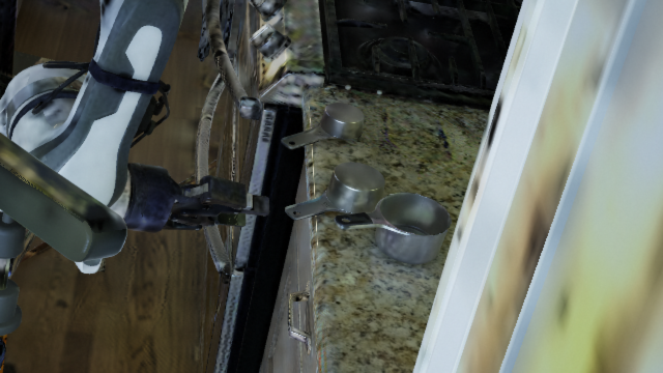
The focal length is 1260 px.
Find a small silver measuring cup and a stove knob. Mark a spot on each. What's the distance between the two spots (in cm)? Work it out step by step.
Small silver measuring cup: pixel (349, 123), depth ~ 165.4 cm
Stove knob: pixel (271, 44), depth ~ 182.7 cm
Gap across the image ~ 16.7 cm
Depth gap = 182.7 - 165.4 = 17.3 cm
Straight-line distance = sqrt(gap across the image**2 + depth gap**2) = sqrt(16.7**2 + 17.3**2) = 24.0 cm
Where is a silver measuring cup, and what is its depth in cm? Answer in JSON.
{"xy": [358, 197], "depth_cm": 151.2}
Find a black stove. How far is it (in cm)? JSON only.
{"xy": [411, 87], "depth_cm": 179.3}
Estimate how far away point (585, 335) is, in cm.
68.7
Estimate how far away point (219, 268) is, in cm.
200.3
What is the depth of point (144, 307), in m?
2.714
